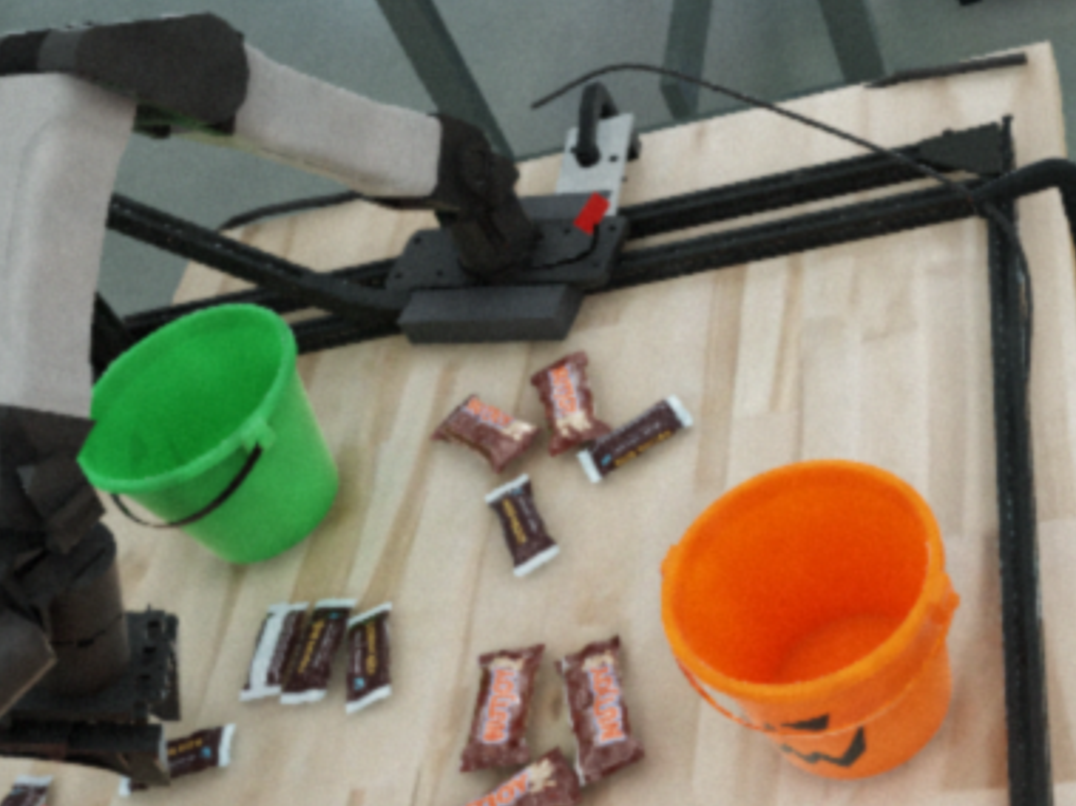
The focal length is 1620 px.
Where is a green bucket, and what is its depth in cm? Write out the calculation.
Position in the image: (220, 438)
Endpoints: (161, 327), (240, 564)
Apparent span = √((240 − 161)² + (564 − 327)²) = 250 px
Real span ≈ 18.2 cm
Distance = focal length × real span / apparent span = 1620 × 18.2 / 250 = 117.9 cm
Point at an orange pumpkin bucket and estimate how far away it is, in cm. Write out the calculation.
Position in the image: (844, 622)
Endpoints: (770, 468), (858, 777)
Apparent span = √((858 − 770)² + (777 − 468)²) = 321 px
Real span ≈ 17.2 cm
Distance = focal length × real span / apparent span = 1620 × 17.2 / 321 = 86.8 cm
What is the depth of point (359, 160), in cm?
107.6
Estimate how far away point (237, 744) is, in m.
1.053
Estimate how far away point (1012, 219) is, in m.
1.104
